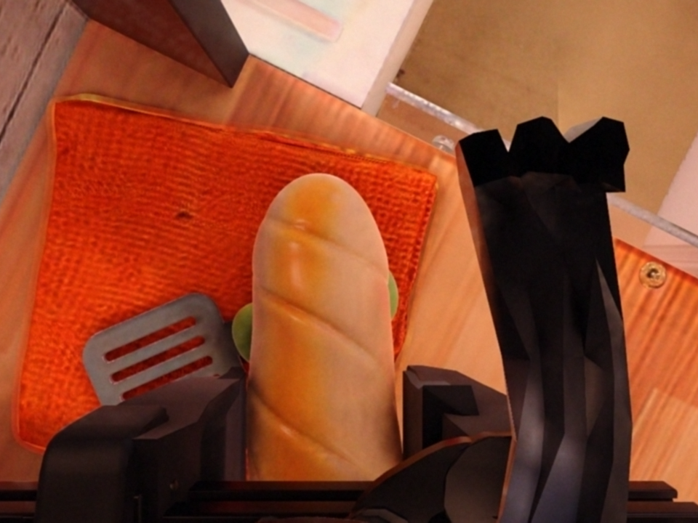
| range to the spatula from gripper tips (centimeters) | 5 |
